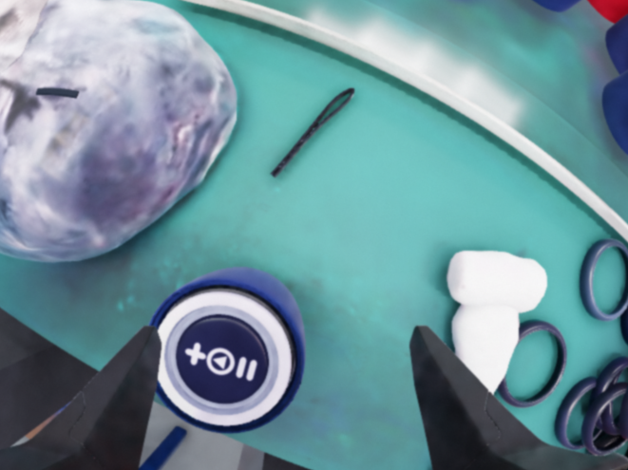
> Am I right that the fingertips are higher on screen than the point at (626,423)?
yes
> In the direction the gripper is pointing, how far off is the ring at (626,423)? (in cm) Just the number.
0.9
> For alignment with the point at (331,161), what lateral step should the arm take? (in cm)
3.3 right
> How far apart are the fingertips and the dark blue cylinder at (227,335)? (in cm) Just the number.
6.5
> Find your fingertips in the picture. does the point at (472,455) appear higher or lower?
lower
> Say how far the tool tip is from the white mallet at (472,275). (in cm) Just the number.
16.6
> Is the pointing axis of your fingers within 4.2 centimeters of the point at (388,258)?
no
